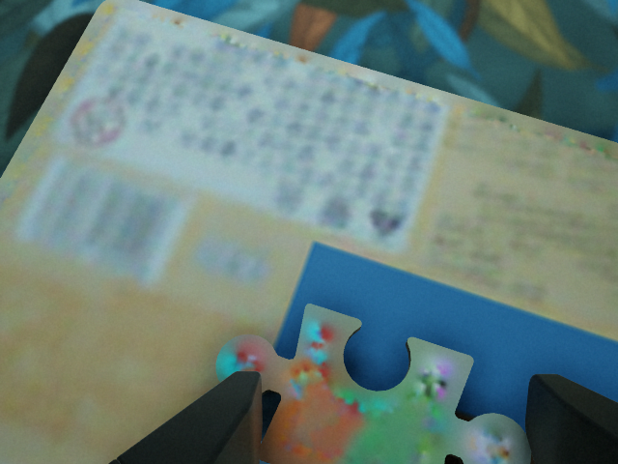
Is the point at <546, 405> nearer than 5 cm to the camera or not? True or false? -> false
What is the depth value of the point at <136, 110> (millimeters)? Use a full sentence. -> Relative to the camera, the point at <136, 110> sits at a depth of 139 mm.
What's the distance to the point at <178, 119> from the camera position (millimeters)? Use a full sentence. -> The camera sees the point at <178, 119> at a depth of 138 mm.
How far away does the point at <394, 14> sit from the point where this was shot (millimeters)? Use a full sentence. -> Looking through the camera, the point at <394, 14> is about 155 mm away.
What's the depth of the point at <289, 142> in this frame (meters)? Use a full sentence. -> Looking through the camera, the point at <289, 142> is about 0.136 m away.
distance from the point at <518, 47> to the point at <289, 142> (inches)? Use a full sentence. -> The point at <518, 47> and the point at <289, 142> sit about 2.3 in from each other.
